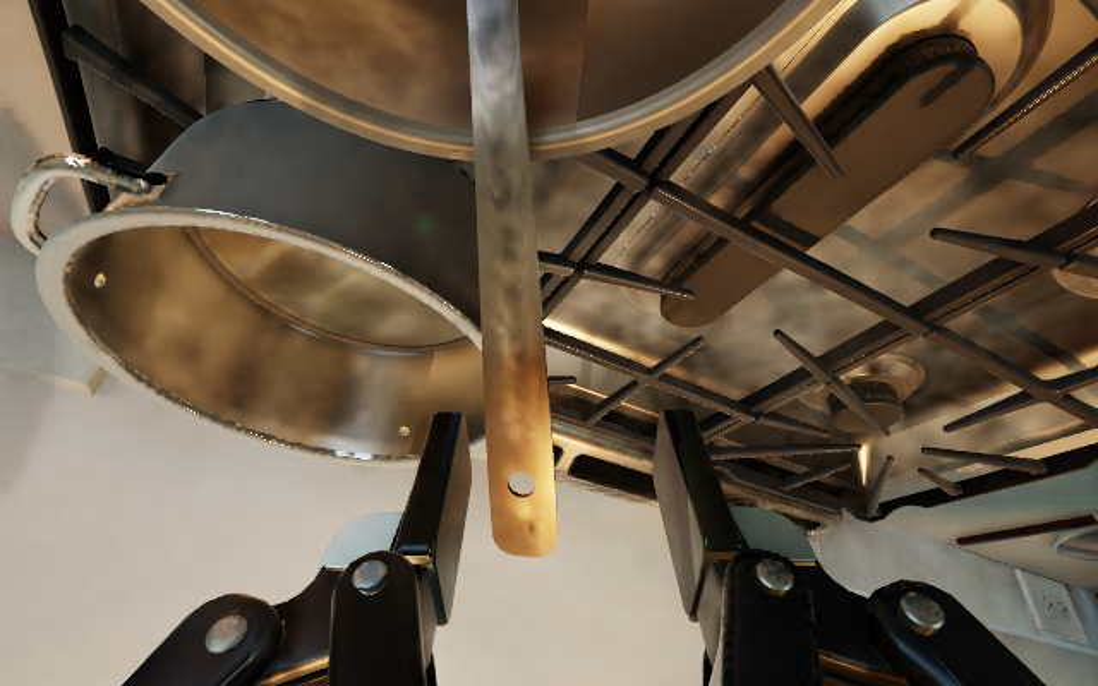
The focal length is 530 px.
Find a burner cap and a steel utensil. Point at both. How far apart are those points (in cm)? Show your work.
Burner cap: pixel (894, 117), depth ≈ 26.5 cm
Steel utensil: pixel (525, 410), depth ≈ 14.6 cm
Gap in the image plane ≈ 22.1 cm
Depth gap = 26.5 - 14.6 = 11.9 cm
Straight-line distance = √(gap in the image plane² + depth gap²) = √(22.1² + 11.9²) = 25.1 cm
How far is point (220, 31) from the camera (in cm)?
11.9
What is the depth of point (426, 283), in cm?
21.5
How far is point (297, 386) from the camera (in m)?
0.37
